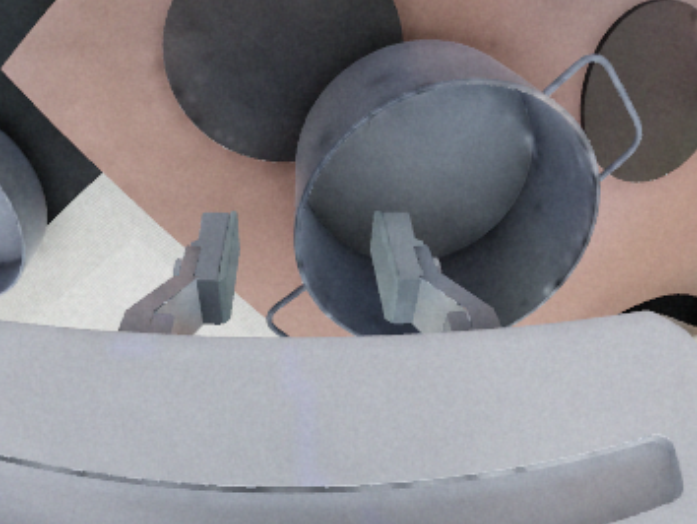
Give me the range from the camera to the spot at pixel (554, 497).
Somewhere near 3 in.
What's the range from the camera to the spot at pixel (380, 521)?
I'd estimate 3 in.
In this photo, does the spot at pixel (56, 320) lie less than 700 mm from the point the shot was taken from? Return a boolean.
true
